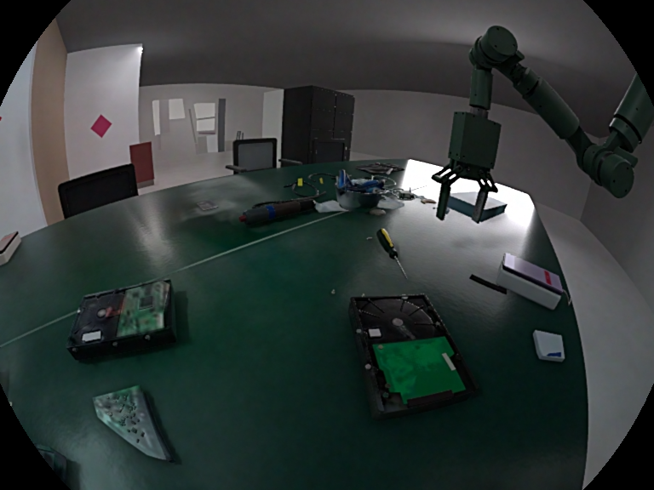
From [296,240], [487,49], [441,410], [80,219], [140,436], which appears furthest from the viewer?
[80,219]

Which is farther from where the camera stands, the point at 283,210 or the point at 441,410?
the point at 283,210

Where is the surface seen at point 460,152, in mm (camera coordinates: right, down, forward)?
(236, -164, 368)

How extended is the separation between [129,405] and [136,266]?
0.273 m

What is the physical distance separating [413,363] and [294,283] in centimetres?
20.0

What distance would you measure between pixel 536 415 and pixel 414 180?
1.155 m

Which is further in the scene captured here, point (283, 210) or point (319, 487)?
point (283, 210)

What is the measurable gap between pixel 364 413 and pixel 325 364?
2.54 inches

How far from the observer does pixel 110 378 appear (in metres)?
0.155

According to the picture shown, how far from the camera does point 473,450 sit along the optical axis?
5.17 inches

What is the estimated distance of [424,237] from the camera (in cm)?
52.4

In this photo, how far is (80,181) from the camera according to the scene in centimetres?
73.3

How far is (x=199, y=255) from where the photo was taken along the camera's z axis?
388mm

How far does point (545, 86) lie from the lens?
0.230 m

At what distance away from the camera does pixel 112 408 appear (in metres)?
0.126

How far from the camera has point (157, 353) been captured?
0.202 meters

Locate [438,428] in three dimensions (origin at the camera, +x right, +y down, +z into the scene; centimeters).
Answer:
(9.9, 16.3, 15.8)
